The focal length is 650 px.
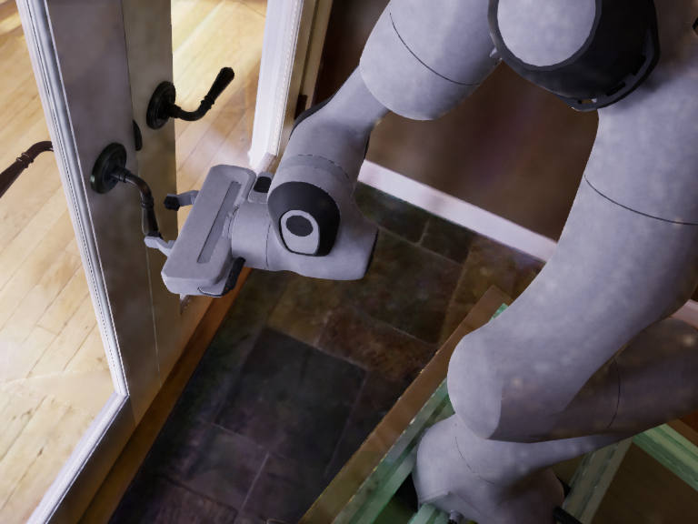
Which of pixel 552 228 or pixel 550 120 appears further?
pixel 552 228

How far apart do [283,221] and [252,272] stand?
113.7 centimetres

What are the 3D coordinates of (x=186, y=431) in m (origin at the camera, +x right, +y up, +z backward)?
(-0.396, -0.414, -1.588)

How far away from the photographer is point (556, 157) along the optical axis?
5.853 ft

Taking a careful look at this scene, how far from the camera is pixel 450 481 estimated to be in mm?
778

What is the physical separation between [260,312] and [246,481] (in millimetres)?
458

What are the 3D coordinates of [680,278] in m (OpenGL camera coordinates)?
(0.248, -0.013, -0.486)

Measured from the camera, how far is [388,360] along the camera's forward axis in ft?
5.912

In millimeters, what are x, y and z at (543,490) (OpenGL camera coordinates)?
(237, -279, -793)

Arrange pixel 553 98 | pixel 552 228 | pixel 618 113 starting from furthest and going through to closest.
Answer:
1. pixel 552 228
2. pixel 553 98
3. pixel 618 113

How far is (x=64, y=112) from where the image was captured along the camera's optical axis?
679 mm

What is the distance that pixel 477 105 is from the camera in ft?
5.724

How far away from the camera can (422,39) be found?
53.6 cm

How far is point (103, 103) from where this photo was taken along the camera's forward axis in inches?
29.10

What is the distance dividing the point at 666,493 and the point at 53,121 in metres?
0.947

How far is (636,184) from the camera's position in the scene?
0.459 m

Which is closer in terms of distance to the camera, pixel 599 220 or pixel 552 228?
pixel 599 220

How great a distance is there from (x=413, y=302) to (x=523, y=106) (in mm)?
628

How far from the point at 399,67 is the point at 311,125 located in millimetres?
239

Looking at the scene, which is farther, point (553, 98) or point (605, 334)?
point (553, 98)

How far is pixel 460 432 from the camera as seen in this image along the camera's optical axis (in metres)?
0.744

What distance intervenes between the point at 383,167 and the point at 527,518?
1.406 m

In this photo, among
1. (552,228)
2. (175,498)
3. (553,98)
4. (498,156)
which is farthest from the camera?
(552,228)
